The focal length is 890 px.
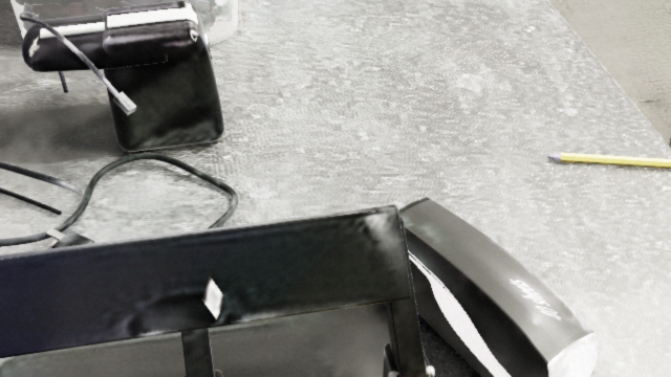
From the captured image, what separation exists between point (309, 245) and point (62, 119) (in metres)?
0.390

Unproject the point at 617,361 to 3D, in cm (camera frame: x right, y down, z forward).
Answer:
(17.8, 11.0, 56.5)

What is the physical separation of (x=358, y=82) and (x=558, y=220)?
24.2 centimetres

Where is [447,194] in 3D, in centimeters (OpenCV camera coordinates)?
(8.7, 0.4, 69.4)

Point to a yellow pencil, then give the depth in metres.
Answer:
(653, 161), 0.715 metres

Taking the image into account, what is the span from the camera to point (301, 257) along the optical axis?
0.466 m

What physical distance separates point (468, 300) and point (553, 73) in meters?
0.364

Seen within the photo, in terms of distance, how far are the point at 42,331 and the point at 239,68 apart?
43.8cm

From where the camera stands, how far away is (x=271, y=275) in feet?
1.517

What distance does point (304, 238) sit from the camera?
1.533ft

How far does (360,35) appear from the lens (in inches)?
34.87

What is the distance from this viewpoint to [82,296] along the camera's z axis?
0.449 metres

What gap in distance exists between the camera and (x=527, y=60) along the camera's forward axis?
848 millimetres

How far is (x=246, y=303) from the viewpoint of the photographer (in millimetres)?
459

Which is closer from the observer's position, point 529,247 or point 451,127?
point 529,247

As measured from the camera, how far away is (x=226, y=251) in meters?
0.461

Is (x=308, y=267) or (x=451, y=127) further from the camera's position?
(x=451, y=127)

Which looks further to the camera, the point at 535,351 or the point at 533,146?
the point at 533,146
